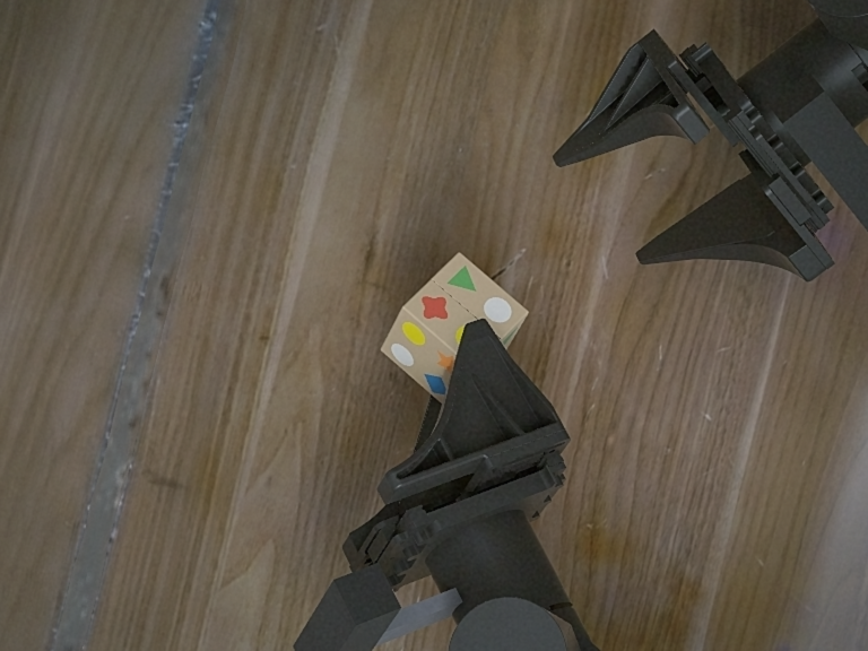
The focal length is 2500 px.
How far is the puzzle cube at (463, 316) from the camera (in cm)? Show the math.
True span ≈ 6.9 cm
Edges: (411, 377), (494, 281)
Span in the image = sqrt((494 - 411)^2 + (377 - 281)^2) = 127 px
Depth = focal length * true span / span in the image = 2500 * 6.9 / 127 = 135.8 cm
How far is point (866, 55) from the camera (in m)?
1.252
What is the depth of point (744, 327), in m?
1.454
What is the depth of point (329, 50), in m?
1.499
